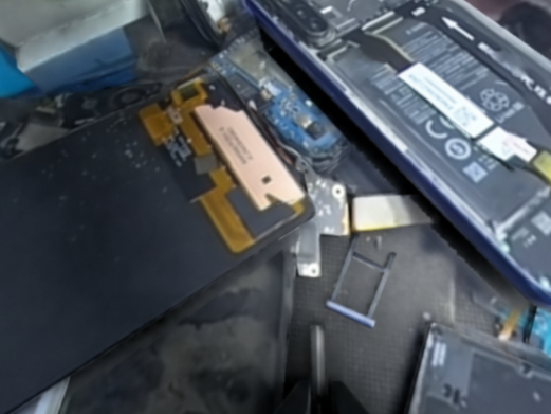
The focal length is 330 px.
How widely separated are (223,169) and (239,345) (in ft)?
0.174

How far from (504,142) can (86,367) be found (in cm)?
13.5

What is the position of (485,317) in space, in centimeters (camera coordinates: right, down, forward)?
(6.6, 3.4, 9.7)

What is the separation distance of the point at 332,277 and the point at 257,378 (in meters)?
0.036

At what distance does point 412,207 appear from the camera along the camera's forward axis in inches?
4.29

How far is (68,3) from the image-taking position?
0.449 feet

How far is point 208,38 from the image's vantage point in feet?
0.527

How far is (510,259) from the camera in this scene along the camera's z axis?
0.081 m

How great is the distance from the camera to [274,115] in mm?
121

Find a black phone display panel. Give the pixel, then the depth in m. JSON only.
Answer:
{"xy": [76, 225], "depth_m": 0.107}

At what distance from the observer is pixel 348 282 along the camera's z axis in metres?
0.107

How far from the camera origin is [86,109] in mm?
131

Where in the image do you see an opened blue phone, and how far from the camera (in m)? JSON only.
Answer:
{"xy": [428, 92], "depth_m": 0.103}

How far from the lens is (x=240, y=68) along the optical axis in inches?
5.36

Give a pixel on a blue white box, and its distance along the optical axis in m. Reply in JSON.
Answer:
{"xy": [77, 65], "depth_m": 0.143}

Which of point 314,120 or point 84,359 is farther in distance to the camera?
point 314,120

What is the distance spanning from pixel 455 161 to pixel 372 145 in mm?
38

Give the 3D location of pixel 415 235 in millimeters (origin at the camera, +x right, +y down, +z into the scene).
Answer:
(49, 10, 110)

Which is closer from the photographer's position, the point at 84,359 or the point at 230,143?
the point at 84,359
